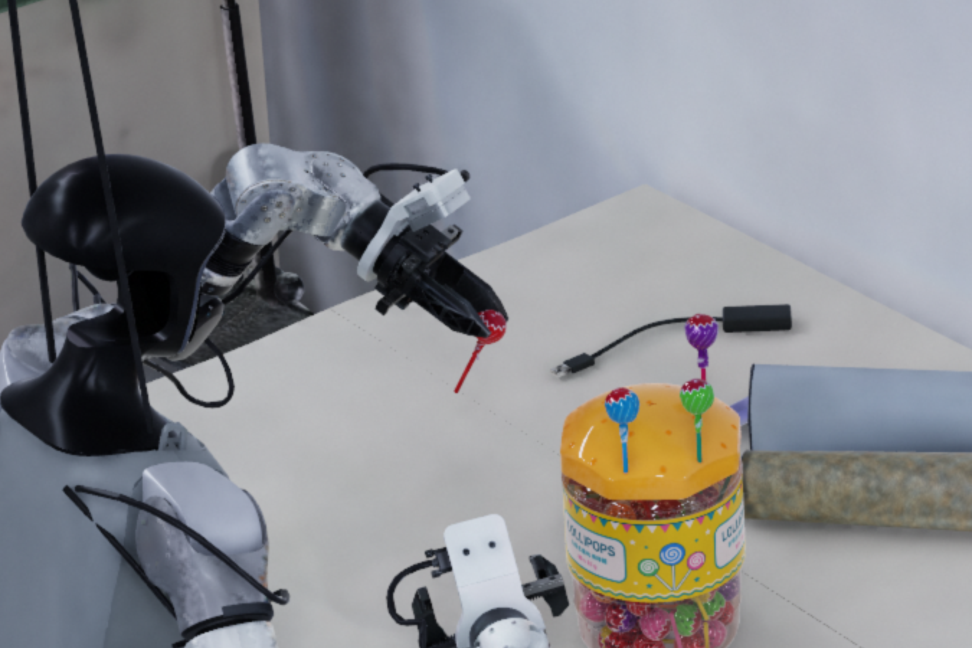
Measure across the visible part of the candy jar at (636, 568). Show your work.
Physical span ≈ 14.1 cm
Edges: (570, 573), (744, 562)
Span in the image = √((744 - 570)² + (573 - 562)²) = 174 px
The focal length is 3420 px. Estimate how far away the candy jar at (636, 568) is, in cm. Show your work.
Distance from the camera = focal length · physical span / span in the image = 3420 · 14.1 / 174 = 277.1 cm
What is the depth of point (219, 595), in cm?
240.9
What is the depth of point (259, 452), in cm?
310.3
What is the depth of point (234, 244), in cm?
274.8
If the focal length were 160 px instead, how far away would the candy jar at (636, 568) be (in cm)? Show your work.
Distance from the camera = focal length · physical span / span in the image = 160 · 14.1 / 174 = 13.0 cm
